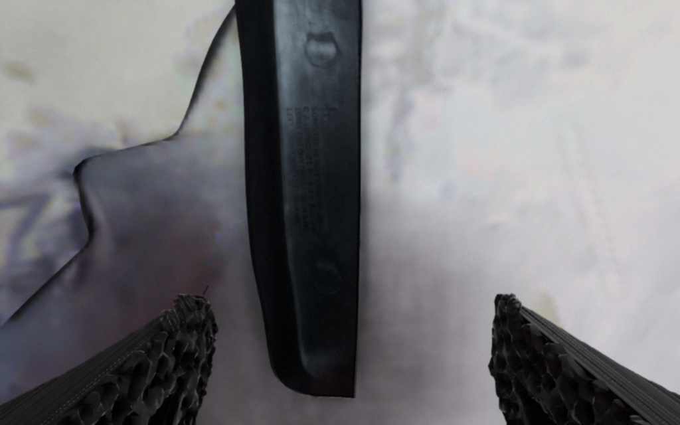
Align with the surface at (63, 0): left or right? Left
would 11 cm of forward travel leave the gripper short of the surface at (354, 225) No
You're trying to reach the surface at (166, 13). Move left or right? Left
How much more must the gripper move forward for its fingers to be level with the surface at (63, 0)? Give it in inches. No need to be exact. 2 in
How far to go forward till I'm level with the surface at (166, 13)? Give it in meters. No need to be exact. 0.06 m
